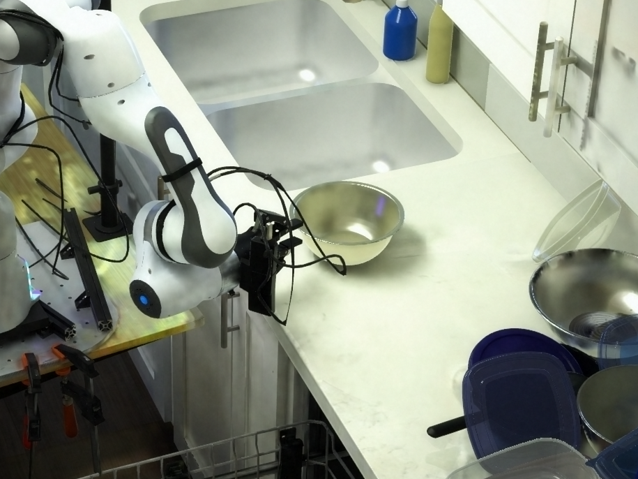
[INFO] the yellow bottle near (445, 33) / the clear plastic container near (597, 220) distance: 0.69 m
[INFO] the spot at (588, 260) / the spot at (602, 316) distance: 0.10 m
[INFO] the spot at (509, 255) / the spot at (153, 173) distance: 0.84 m
[INFO] the spot at (253, 378) / the spot at (171, 332) distance: 0.19 m
[INFO] the yellow bottle near (445, 33) range from camera: 3.59 m
